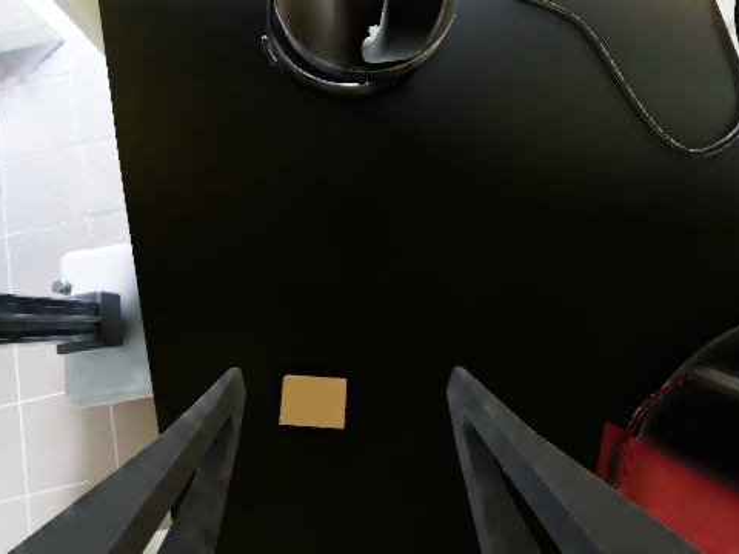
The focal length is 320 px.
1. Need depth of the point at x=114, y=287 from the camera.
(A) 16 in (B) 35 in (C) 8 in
B
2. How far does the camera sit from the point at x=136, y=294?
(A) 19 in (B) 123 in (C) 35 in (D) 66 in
C
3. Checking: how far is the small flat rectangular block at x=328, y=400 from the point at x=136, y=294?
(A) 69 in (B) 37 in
B
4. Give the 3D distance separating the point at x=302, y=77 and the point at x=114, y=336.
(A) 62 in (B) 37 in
B
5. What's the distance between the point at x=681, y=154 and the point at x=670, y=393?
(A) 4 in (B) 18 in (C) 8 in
C
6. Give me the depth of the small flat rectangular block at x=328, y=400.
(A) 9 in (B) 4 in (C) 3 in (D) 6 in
A
